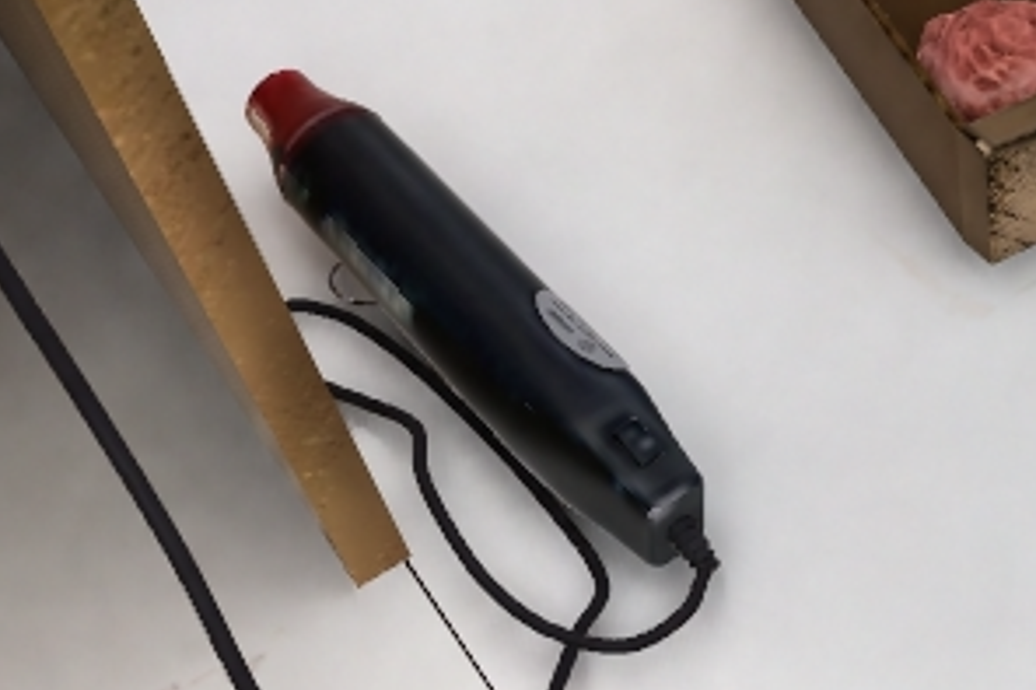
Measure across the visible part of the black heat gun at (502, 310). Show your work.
Physical size ≈ 4.3 cm
Endpoints: (441, 372), (536, 277)
Size in the image = √((536 - 441)² + (372 - 277)²) = 134 px
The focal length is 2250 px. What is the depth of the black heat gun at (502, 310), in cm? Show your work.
Depth = focal length × physical size / size in the image = 2250 × 4.3 / 134 = 72.2 cm
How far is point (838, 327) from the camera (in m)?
0.748
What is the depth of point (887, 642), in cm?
68.3
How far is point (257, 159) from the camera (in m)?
0.820
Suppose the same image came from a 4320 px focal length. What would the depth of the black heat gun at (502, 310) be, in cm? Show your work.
Depth = focal length × physical size / size in the image = 4320 × 4.3 / 134 = 138.6 cm
